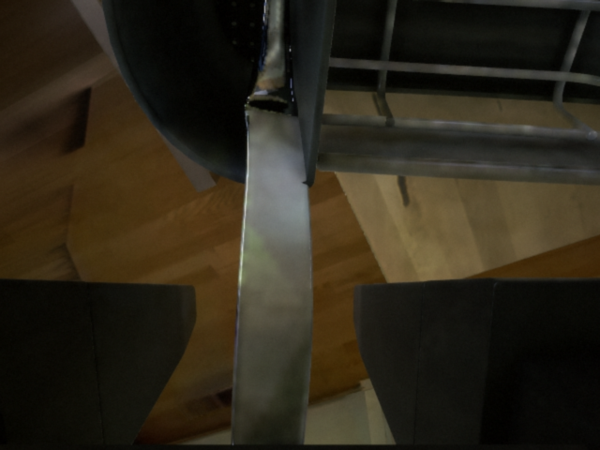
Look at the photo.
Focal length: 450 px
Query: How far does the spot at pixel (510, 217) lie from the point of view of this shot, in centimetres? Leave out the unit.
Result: 30.9
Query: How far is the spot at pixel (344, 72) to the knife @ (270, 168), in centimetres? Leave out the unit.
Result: 11.4
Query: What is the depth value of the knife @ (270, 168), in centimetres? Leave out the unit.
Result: 13.1
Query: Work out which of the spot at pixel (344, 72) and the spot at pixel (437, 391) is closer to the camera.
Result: spot at pixel (437, 391)
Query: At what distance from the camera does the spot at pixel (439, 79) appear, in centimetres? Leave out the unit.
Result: 22.5
